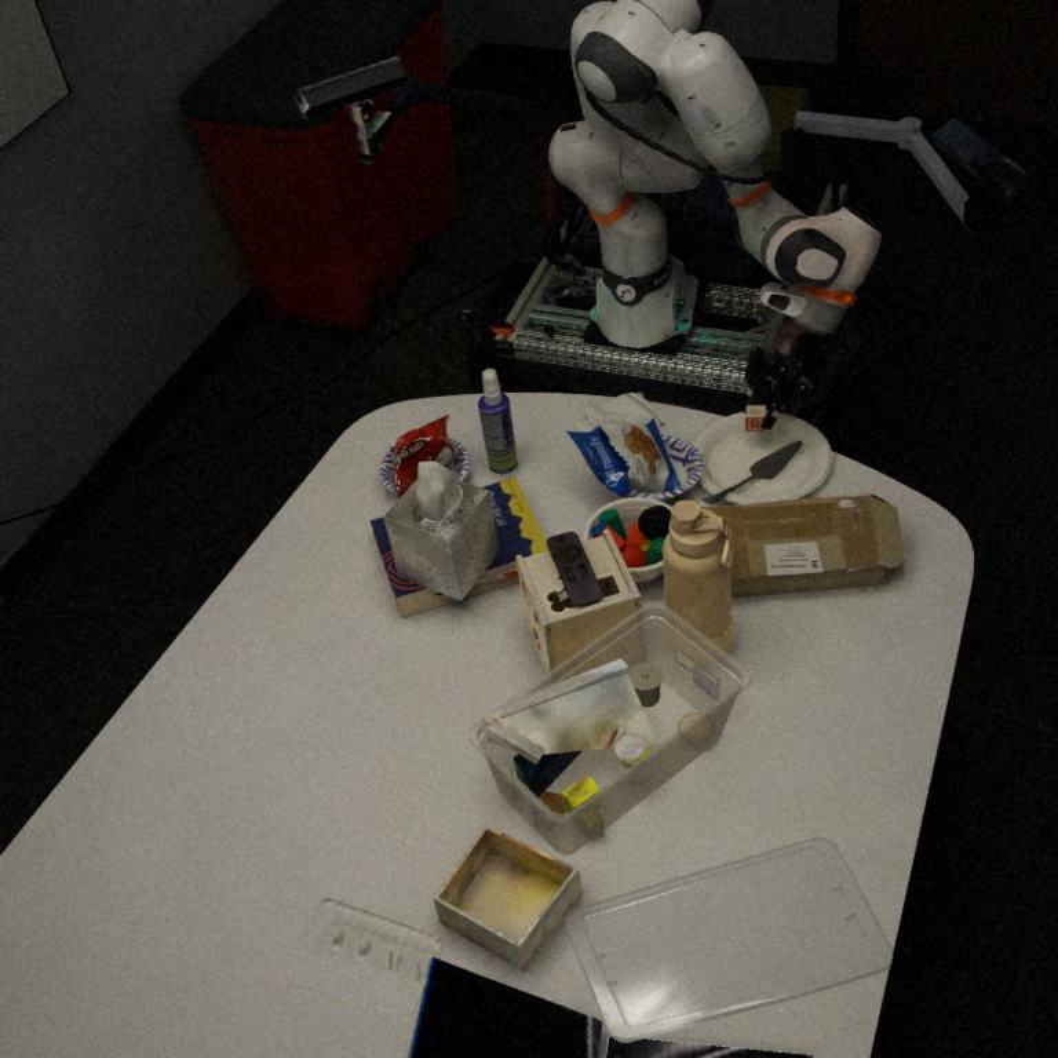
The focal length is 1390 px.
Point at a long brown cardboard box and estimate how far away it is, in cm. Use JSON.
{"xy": [812, 553], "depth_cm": 201.9}
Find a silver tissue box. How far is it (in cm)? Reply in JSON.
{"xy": [433, 566], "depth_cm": 202.5}
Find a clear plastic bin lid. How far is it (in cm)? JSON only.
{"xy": [810, 890], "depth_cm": 169.7}
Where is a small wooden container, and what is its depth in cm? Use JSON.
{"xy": [528, 903], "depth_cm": 173.1}
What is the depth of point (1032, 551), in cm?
308.2
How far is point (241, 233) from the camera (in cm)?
366.4
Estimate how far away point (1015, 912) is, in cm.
248.5
